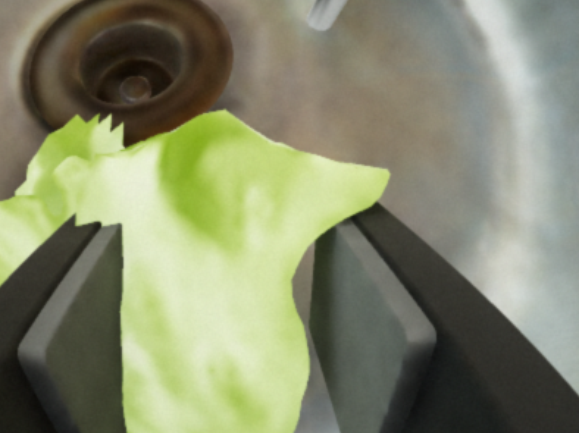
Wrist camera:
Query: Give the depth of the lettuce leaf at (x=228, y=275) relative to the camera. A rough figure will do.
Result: Around 0.05 m.
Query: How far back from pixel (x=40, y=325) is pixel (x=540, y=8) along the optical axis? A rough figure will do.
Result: Pixel (x=540, y=8) is 0.10 m farther back.
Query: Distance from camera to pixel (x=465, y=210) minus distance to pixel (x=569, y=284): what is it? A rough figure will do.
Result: That's about 0.03 m.
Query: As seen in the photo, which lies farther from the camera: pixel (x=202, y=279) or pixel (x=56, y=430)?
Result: Probably pixel (x=202, y=279).
